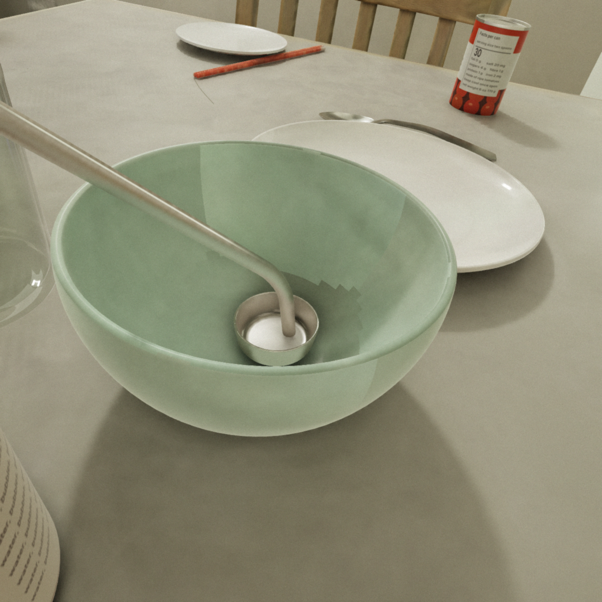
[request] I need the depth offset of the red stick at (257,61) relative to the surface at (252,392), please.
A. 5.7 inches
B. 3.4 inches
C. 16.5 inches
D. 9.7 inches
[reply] C. 16.5 inches
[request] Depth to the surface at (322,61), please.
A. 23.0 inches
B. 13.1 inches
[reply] A. 23.0 inches
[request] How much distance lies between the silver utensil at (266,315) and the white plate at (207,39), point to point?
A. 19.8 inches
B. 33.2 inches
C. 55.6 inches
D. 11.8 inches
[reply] A. 19.8 inches
